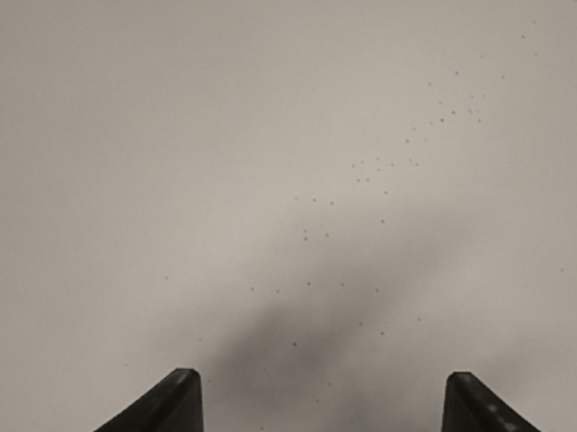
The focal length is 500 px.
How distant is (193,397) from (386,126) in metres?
0.176

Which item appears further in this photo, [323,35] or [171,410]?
[323,35]

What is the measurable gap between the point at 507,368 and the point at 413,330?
5.3 centimetres

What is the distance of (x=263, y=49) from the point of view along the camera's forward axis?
0.257 m

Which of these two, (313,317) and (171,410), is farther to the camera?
(313,317)

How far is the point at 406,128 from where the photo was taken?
250 mm

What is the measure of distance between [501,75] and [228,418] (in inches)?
8.80

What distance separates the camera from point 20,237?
263 mm

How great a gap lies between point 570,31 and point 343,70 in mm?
119

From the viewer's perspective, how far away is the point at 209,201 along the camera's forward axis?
0.842 ft

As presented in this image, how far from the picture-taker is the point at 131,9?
0.262 meters

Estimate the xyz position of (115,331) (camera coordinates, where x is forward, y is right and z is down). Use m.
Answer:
(0.259, -0.085, 0.058)

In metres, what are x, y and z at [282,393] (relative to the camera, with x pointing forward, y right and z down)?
(0.252, -0.002, 0.090)

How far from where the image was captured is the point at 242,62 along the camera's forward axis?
257 millimetres

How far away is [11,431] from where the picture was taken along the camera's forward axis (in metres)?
0.261

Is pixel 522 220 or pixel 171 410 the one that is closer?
pixel 171 410

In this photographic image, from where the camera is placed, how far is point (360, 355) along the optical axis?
24.9 cm

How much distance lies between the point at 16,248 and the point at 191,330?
0.094m

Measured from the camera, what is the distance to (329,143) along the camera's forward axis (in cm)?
25.3

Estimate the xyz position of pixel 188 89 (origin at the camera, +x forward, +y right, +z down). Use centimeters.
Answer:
(25.9, -4.8, -6.3)

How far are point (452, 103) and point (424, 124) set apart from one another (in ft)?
0.059
